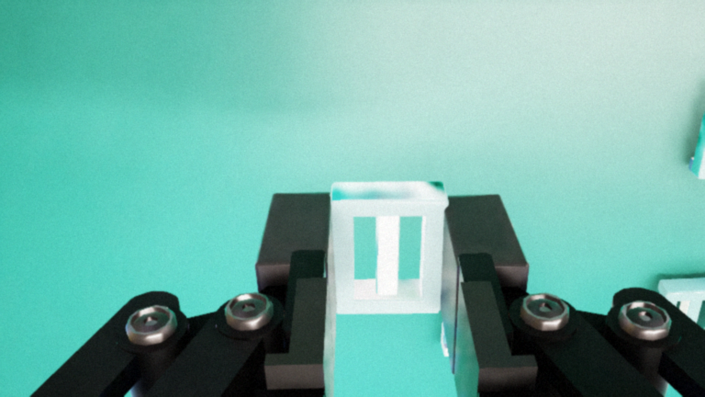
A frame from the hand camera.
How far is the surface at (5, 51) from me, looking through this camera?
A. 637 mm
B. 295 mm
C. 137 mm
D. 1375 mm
C
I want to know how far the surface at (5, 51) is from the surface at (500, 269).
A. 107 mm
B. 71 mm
A
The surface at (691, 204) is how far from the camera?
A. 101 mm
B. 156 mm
B
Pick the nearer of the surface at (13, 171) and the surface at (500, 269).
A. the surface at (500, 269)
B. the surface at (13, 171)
A
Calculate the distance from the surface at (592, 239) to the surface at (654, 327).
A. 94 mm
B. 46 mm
A
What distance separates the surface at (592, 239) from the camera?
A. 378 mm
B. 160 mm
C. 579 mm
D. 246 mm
B
